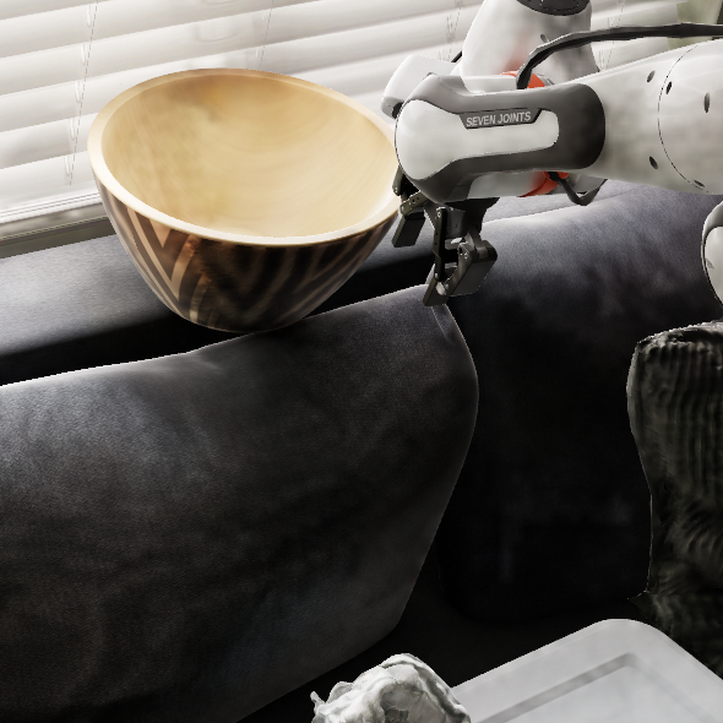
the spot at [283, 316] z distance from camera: 270 cm
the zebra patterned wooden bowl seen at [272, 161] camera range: 283 cm
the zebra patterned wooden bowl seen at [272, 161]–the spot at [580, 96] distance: 81 cm
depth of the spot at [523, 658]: 274 cm
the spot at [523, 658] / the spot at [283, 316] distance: 40 cm
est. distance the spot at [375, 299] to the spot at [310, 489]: 24 cm
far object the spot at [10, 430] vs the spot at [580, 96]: the spot at [10, 430]
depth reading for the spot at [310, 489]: 264 cm
